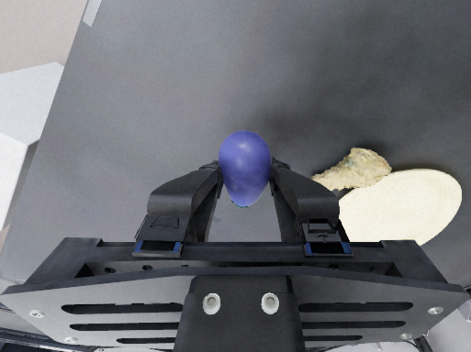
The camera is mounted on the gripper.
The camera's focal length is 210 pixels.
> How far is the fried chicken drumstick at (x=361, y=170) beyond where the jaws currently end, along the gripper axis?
roughly 3.3 centimeters
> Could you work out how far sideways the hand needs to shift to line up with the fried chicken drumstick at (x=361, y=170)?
right by 11.7 centimeters
